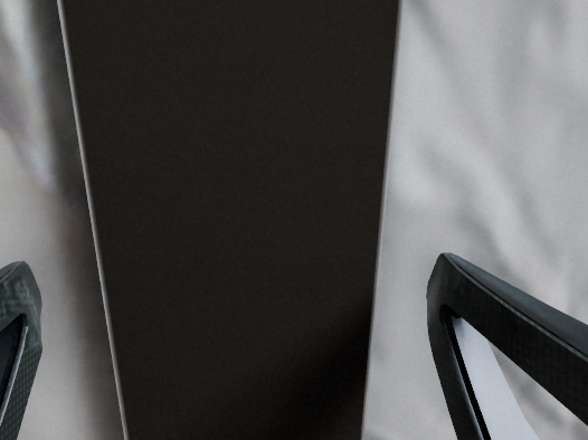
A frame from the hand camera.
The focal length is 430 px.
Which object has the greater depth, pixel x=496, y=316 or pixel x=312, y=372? pixel x=312, y=372
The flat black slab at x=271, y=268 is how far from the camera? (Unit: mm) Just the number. 107
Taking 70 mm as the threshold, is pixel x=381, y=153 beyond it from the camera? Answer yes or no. Yes
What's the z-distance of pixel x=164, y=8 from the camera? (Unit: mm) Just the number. 86
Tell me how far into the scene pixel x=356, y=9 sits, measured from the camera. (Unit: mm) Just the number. 92
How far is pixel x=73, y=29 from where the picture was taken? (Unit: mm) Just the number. 84
